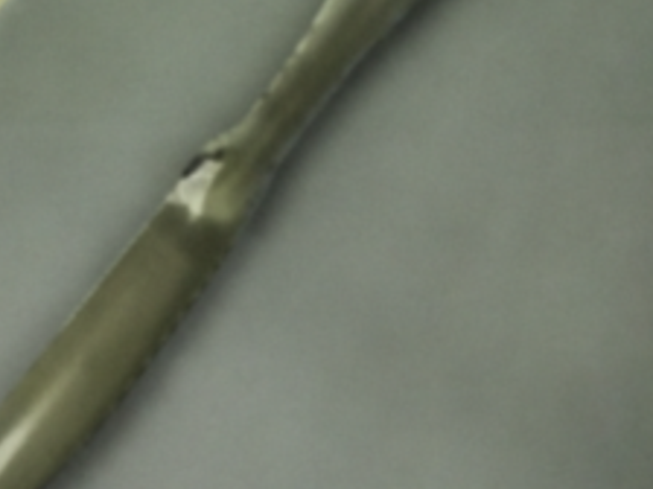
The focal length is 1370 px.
| the table knife at (77, 362) depth | 26.5 cm |
| camera depth of the spot at pixel (182, 452) | 26.3 cm |
| the spot at pixel (581, 426) z-depth | 28.6 cm |
| measured depth of the spot at pixel (546, 452) | 28.1 cm |
| the spot at pixel (604, 13) ↔ the table knife at (77, 362) distance | 16.7 cm |
| farther object (the spot at pixel (604, 13) | the spot at pixel (397, 219)) | the spot at pixel (604, 13) |
| direct distance the spot at pixel (502, 269)–the spot at pixel (351, 487) | 6.4 cm |
| lens-to-spot at pixel (502, 269) distance | 30.3 cm |
